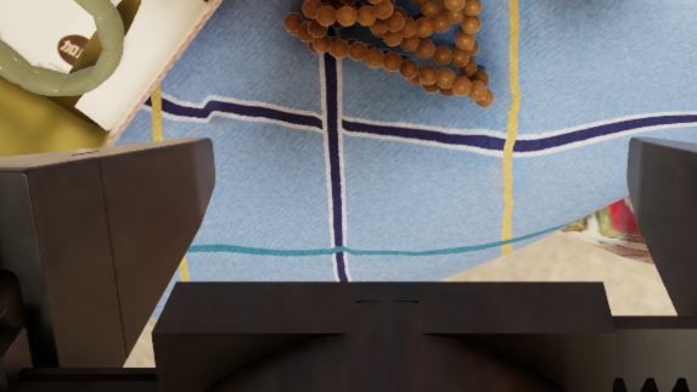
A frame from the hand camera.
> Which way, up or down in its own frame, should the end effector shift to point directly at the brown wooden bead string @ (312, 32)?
down
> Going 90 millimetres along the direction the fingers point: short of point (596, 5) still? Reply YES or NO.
YES.
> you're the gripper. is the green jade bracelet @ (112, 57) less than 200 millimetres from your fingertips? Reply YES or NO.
NO.
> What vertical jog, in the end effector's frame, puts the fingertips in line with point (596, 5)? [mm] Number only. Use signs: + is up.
-25
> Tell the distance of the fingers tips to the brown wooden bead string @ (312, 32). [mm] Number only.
213
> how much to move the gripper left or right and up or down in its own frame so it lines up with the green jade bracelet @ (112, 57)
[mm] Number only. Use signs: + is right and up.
(-142, -54)
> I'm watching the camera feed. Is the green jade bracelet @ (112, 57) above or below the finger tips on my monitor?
Above.
